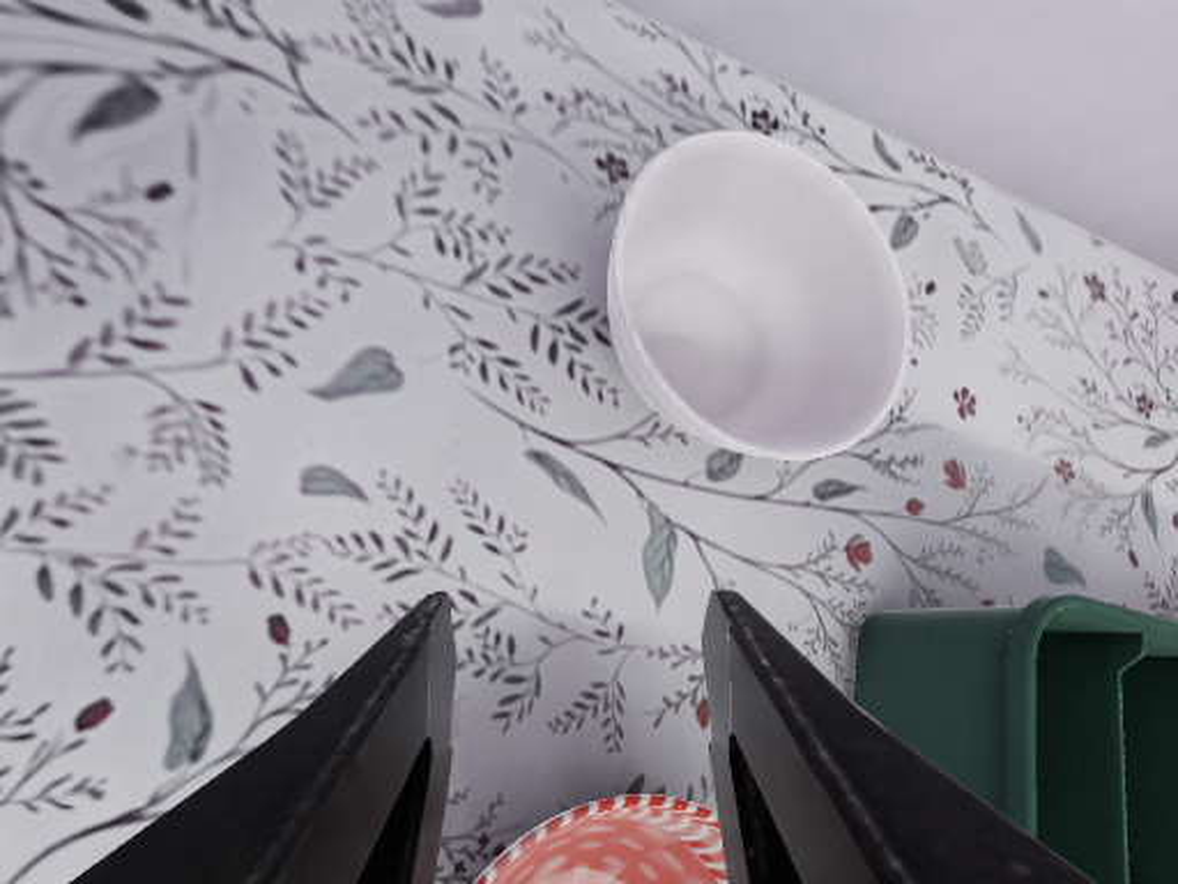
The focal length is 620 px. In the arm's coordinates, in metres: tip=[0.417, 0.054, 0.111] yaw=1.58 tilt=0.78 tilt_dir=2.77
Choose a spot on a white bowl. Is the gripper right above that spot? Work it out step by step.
White bowl: pixel (753, 258)
Going straight down, the gripper lands at: (457, 594)
Offset right in the image ≈ 0.116 m
Offset up in the image ≈ 0.137 m
Image right, in the arm's axes = (cos(yaw), sin(yaw)) = (cos(1.58), sin(1.58)) = (-0.009, 1.000)
Image up, in the arm's axes = (-sin(yaw), cos(yaw)) = (-1.000, -0.009)
Move = offset right * image right + offset up * image up = 0.116 * (-0.009, 1.000) + 0.137 * (-1.000, -0.009) = (-0.138, 0.115) m
Target = tip + move = (0.417, 0.054) + (-0.138, 0.115) = (0.279, 0.169) m
Distance to move = sqrt((-0.138)^2 + 0.115^2) = 0.180 m
Lined up (within 0.02 m)? 0.180 >= 0.02, so no
